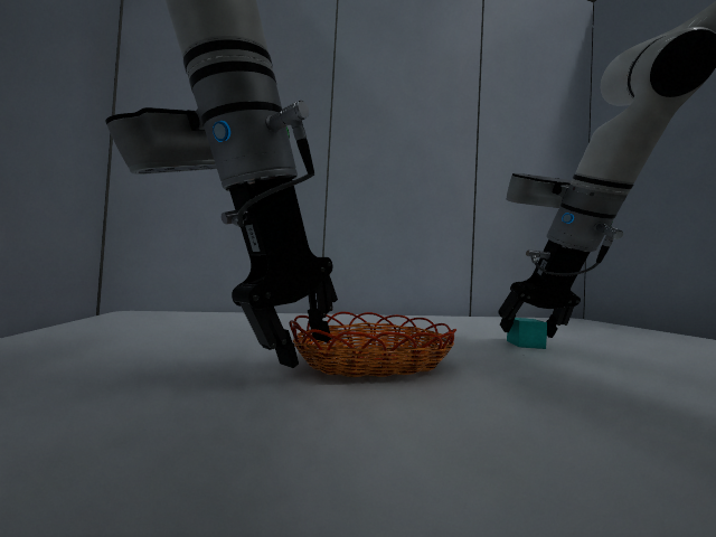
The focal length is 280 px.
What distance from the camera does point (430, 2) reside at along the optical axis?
76.5 centimetres

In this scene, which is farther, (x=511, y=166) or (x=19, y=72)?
(x=511, y=166)

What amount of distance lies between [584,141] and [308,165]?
1089mm

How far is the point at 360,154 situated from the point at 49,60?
1.794 ft

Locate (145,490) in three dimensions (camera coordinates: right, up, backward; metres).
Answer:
(-0.088, -0.092, -0.117)

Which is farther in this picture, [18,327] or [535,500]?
[18,327]

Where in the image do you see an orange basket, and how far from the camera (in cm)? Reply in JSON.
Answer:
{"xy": [328, 352], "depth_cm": 24.1}

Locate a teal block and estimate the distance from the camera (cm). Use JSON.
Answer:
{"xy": [521, 333], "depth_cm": 42.0}

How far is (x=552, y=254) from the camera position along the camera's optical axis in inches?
14.69

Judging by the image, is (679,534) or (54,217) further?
(54,217)

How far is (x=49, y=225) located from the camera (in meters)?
0.434

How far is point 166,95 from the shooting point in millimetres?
600

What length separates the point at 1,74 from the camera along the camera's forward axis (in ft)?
1.139

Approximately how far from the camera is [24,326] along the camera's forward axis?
400 millimetres

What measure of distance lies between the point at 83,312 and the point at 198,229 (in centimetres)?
24.9

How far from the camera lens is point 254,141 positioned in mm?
188

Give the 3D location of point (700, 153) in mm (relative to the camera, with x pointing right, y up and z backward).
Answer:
(809, 271, -666)

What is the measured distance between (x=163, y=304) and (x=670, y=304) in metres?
1.189

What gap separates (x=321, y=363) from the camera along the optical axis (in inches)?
9.73
